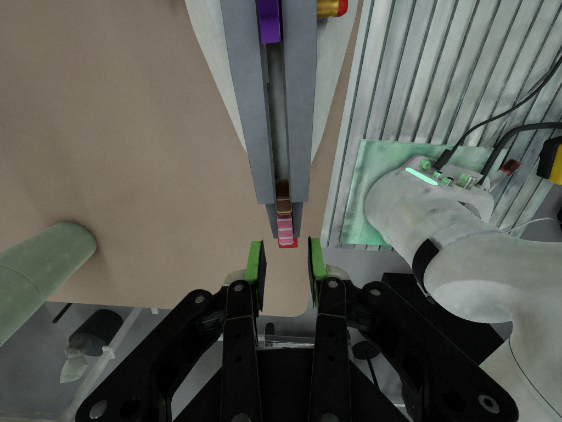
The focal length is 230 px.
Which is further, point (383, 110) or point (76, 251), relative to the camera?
point (383, 110)

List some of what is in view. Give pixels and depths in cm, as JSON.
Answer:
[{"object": "pink striped block", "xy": [287, 232], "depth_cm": 17.5}]

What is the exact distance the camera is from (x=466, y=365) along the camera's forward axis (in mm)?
78

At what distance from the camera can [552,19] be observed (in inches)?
13.75

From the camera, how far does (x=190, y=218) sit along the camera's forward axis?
0.35 m

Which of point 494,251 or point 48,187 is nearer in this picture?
point 494,251

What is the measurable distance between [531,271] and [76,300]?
2.094 feet

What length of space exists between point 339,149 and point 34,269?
1.555 feet

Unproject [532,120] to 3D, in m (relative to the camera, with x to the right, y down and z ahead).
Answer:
(0.445, -0.160, 0.414)

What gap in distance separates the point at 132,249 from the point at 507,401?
0.43 metres

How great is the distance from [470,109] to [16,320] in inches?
27.54

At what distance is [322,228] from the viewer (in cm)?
52.4

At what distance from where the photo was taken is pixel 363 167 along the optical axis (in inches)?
17.47

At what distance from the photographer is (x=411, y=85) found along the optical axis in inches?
15.57

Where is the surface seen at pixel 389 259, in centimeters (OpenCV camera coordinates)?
(69.0, 30.6, 149.2)

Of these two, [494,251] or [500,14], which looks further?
[500,14]

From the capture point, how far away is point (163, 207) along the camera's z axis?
13.45 inches

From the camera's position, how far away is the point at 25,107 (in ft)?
0.93
